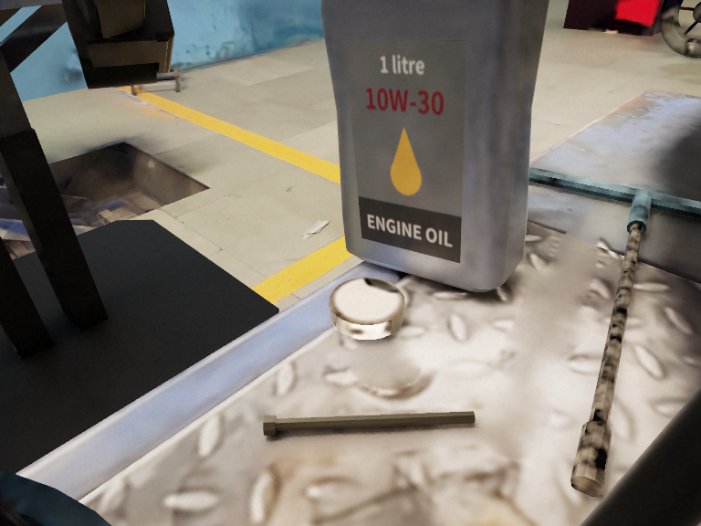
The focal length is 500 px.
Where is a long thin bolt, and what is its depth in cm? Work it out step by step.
Pixel: (289, 424)
Endpoints: (262, 425), (474, 412)
Size in pixels = √((474 − 262)² + (425 − 412)²) = 212 px
Real size ≈ 9.6 cm
Depth = focal length × real size / size in pixels = 500 × 9.6 / 212 = 22.6 cm
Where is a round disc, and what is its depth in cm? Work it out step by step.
Pixel: (383, 301)
Endpoints: (329, 308), (404, 308)
Size in pixels = 404 − 329 = 75 px
Real size ≈ 4.2 cm
Depth = focal length × real size / size in pixels = 500 × 4.2 / 75 = 28.0 cm
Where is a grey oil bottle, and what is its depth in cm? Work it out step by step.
Pixel: (439, 161)
Endpoints: (338, 146), (530, 146)
Size in pixels = 530 − 338 = 192 px
Real size ≈ 11.0 cm
Depth = focal length × real size / size in pixels = 500 × 11.0 / 192 = 28.6 cm
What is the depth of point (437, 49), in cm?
23.9
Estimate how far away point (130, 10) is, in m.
0.49
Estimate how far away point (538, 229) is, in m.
0.37
